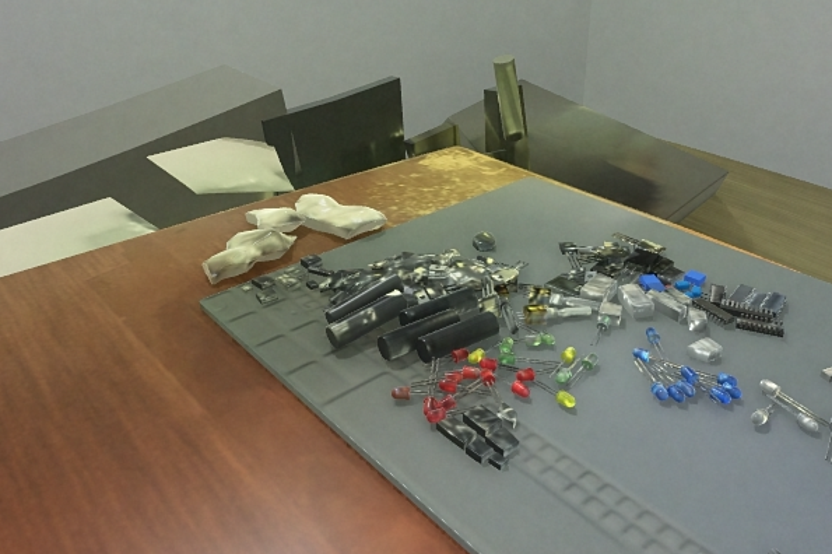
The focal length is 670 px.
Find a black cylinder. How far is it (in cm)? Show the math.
Pixel: (460, 335)
Edge pixels: (418, 352), (499, 320)
Size in the image = √((499 − 418)² + (352 − 320)²) = 87 px
Real size ≈ 4.8 cm
Depth = focal length × real size ÷ size in the image = 670 × 4.8 ÷ 87 = 37.0 cm
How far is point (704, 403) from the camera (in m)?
0.319
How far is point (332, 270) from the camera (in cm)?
43.1
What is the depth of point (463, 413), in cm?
31.0
